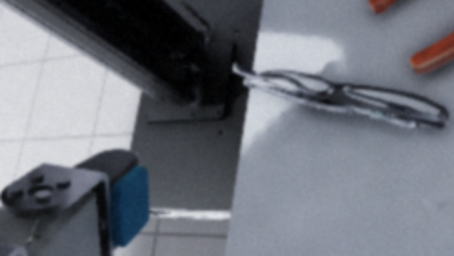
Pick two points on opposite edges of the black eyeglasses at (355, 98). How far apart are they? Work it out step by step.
Physical size ~ 13.0 cm
Opposite edges: (234, 72), (448, 118)
Apparent size = sqrt((448 - 234)**2 + (118 - 72)**2) = 219 px
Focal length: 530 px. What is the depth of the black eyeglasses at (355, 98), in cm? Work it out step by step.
Distance = focal length * physical size / apparent size = 530 * 13.0 / 219 = 31.5 cm
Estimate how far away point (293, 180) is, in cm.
33.1
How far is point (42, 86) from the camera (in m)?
1.816
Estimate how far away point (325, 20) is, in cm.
36.0
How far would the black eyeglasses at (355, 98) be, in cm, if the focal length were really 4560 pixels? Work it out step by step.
Distance = focal length * physical size / apparent size = 4560 * 13.0 / 219 = 270.7 cm
